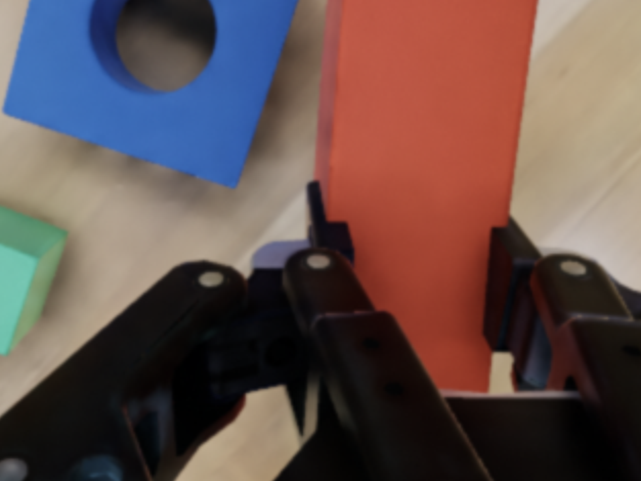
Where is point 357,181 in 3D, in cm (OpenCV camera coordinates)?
(0.7, -1.2, 13.8)

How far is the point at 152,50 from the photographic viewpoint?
238 millimetres

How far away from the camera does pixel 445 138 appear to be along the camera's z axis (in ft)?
0.452

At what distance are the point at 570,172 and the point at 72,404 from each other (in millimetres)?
220

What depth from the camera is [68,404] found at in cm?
8.4

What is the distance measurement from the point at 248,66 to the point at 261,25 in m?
0.012

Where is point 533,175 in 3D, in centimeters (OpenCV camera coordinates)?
(7.7, -2.4, 26.1)

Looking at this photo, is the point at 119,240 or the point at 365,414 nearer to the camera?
the point at 365,414

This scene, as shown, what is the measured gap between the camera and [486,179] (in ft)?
0.460

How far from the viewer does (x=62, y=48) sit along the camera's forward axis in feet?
0.655

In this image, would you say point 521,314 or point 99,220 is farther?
point 99,220

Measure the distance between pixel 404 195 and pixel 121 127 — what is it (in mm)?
105

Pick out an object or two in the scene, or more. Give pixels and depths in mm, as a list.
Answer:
- blue square block (80, 11): 198 mm

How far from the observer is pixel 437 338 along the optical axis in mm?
147

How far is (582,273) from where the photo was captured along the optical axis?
122 millimetres

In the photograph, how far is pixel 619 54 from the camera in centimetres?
25.4

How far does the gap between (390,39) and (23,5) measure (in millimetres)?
157

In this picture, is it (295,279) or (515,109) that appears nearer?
(295,279)
